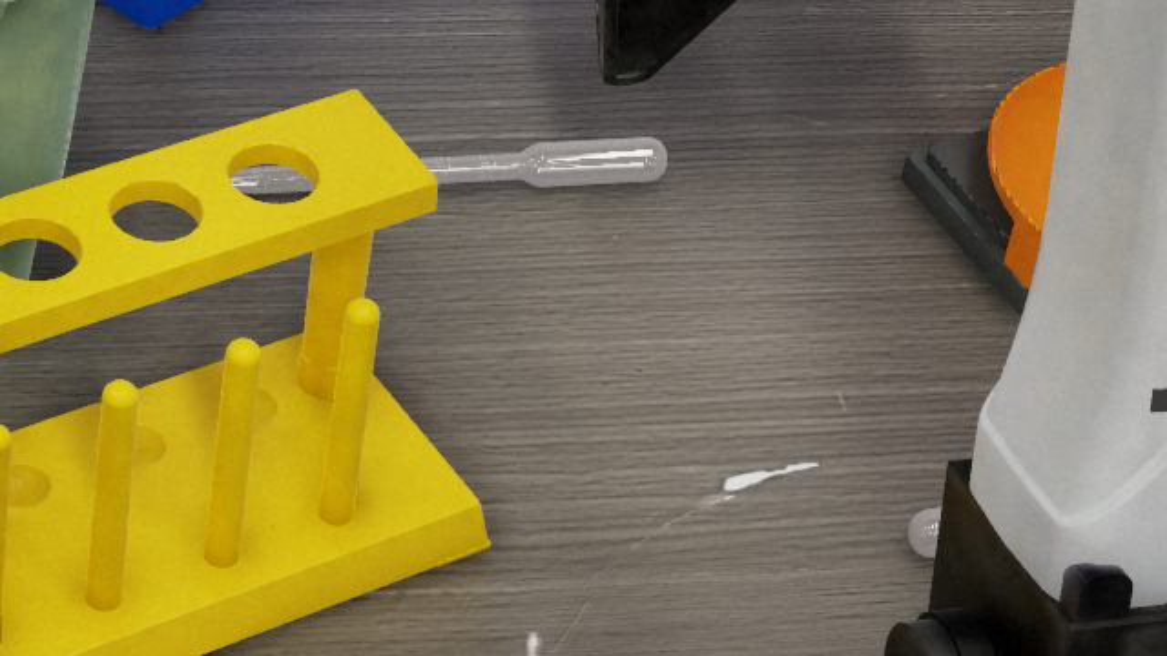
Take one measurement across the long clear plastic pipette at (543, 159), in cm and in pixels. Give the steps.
Actual span ≈ 1.2 cm
Opposite edges: (542, 142), (545, 187)
Apparent span = sqrt((545 - 542)^2 + (187 - 142)^2) = 45 px
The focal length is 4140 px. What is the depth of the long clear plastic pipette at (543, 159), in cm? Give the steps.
Distance from the camera = focal length * actual span / apparent span = 4140 * 1.2 / 45 = 110.4 cm
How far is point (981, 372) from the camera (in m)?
1.10
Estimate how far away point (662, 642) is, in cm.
101.1
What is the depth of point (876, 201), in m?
1.15
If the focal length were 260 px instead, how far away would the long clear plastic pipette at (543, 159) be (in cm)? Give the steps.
Distance from the camera = focal length * actual span / apparent span = 260 * 1.2 / 45 = 6.9 cm
